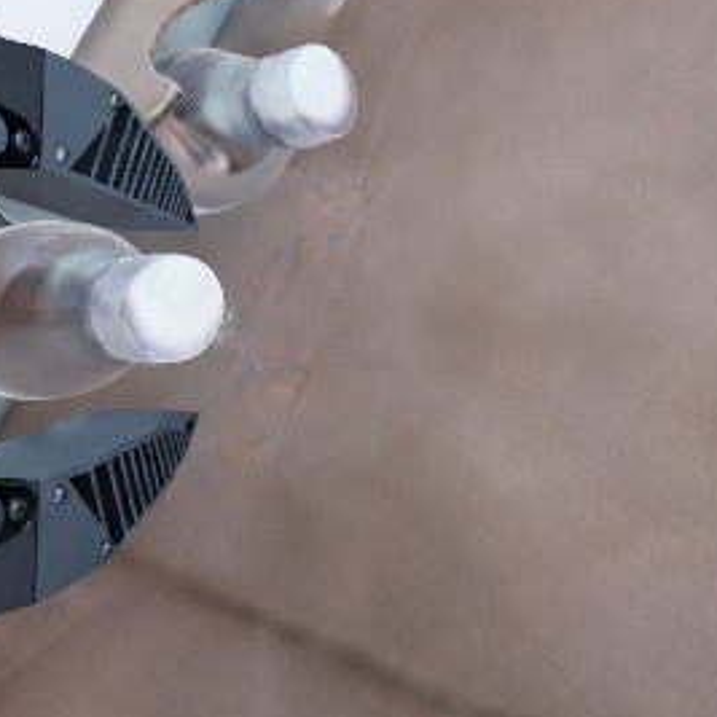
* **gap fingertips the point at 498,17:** 18.7 cm
